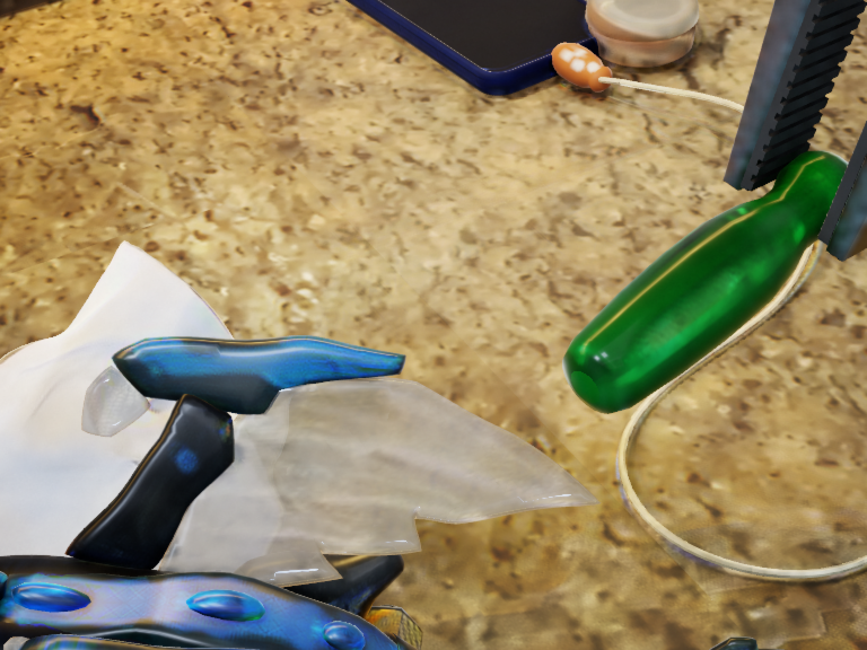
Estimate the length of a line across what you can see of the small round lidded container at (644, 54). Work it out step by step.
Actual size ≈ 4.1 cm
Edges: (598, 46), (691, 45)
Size in the image = √((691 − 598)² + (46 − 45)²) = 93 px
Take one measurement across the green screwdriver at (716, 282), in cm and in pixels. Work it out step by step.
Actual size ≈ 2.3 cm
Edges: (680, 240), (749, 320)
Size in the image = √((749 − 680)² + (320 − 240)²) = 106 px
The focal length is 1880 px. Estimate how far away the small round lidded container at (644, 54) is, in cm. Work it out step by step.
Depth = focal length × actual size / size in the image = 1880 × 4.1 / 93 = 82.9 cm
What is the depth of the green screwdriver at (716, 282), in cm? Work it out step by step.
Depth = focal length × actual size / size in the image = 1880 × 2.3 / 106 = 40.8 cm
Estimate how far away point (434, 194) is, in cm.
75.7
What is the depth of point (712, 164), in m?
0.760
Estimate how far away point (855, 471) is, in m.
0.609
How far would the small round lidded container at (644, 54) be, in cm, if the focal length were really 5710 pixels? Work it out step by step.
Depth = focal length × actual size / size in the image = 5710 × 4.1 / 93 = 251.7 cm
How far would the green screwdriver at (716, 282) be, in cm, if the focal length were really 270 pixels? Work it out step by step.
Depth = focal length × actual size / size in the image = 270 × 2.3 / 106 = 5.9 cm
